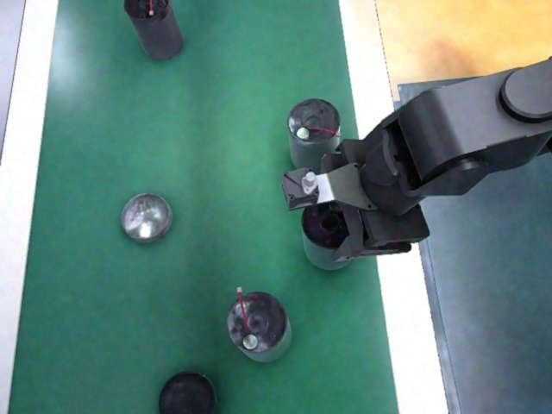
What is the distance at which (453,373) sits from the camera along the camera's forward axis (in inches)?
21.09

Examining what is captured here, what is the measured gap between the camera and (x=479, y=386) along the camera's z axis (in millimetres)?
529

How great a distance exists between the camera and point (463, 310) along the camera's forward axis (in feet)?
1.833

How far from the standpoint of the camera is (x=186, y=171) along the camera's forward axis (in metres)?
0.656

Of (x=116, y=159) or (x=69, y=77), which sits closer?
(x=116, y=159)

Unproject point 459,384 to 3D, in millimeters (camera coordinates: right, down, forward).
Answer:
(188, 182, 531)

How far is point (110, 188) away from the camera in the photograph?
0.655 metres

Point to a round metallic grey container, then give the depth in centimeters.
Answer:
[151,225], 62.2 centimeters

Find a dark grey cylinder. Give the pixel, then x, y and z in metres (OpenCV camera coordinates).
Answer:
[158, 34], at (-0.154, -0.225, 0.679)

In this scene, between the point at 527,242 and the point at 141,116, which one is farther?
the point at 141,116

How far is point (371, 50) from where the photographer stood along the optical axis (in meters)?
0.700

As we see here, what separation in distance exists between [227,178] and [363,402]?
0.303 m

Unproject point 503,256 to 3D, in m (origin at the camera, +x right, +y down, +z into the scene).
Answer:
(0.253, 0.055, 0.577)

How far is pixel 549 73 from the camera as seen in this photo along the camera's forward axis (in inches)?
14.64

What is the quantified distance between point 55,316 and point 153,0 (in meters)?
0.411

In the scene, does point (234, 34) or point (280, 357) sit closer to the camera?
point (280, 357)

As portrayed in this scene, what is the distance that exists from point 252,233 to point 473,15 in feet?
1.399

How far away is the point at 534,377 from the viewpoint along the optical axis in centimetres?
52.8

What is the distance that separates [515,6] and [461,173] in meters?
0.454
